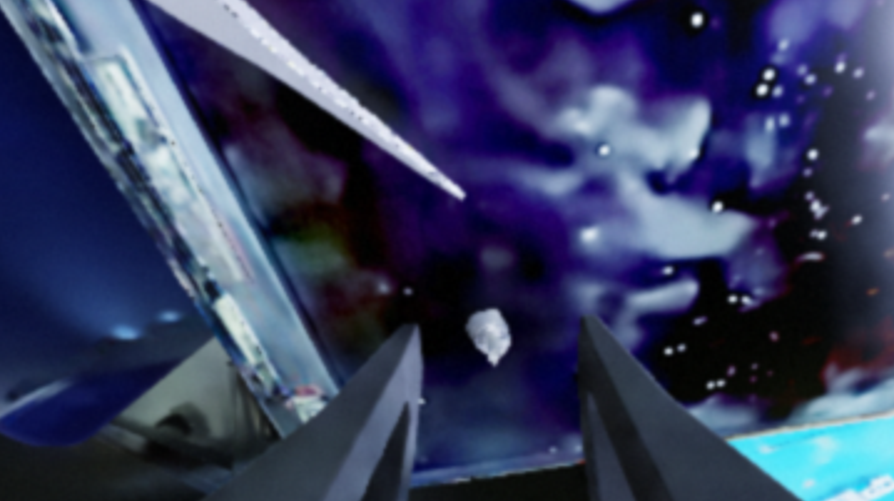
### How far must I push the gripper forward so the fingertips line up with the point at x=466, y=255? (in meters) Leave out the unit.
0.006

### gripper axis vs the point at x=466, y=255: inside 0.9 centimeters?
No

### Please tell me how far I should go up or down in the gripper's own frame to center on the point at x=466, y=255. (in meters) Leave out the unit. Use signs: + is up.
0.018

